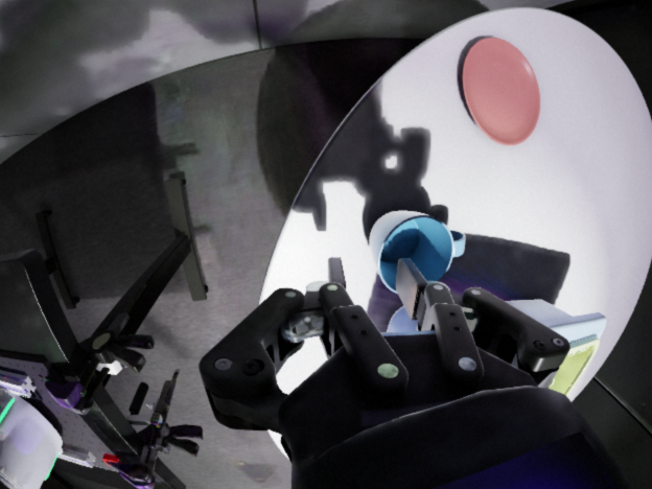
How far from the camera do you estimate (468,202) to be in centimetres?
22.4

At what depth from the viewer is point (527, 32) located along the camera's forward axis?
0.575 feet

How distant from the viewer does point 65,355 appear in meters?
0.247

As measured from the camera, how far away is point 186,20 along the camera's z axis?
22.49 inches

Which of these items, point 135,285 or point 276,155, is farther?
point 276,155

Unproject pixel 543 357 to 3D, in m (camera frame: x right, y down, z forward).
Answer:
(0.078, 0.041, 0.076)

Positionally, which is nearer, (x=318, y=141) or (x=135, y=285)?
(x=135, y=285)

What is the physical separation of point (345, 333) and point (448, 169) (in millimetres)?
178

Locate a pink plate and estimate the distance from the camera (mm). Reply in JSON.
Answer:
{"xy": [494, 93], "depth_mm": 190}

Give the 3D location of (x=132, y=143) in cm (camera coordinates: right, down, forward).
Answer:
(-87.5, -45.4, 102.8)

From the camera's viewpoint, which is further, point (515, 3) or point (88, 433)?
point (515, 3)

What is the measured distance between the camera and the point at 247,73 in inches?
40.50

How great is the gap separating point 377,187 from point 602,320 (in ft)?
0.939

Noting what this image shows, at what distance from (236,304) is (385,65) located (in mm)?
1360

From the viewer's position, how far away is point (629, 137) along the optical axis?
0.240 meters

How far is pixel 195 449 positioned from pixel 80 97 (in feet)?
4.280

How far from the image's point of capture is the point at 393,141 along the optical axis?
19.7 cm

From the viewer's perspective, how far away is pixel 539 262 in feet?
0.879
